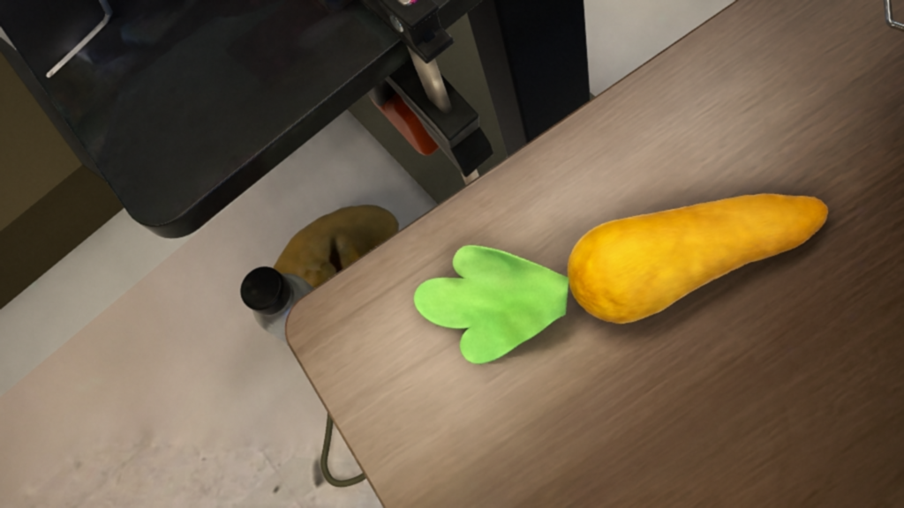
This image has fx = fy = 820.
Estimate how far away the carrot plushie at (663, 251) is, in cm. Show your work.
Physical span ~ 17.1 cm
Edge pixels: (425, 318), (826, 206)
Apparent span = sqrt((826 - 425)**2 + (318 - 206)**2) = 416 px
Distance from the camera = focal length * physical span / apparent span = 820 * 17.1 / 416 = 33.7 cm
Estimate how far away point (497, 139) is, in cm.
118.2
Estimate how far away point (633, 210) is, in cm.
36.3
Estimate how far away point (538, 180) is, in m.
0.38
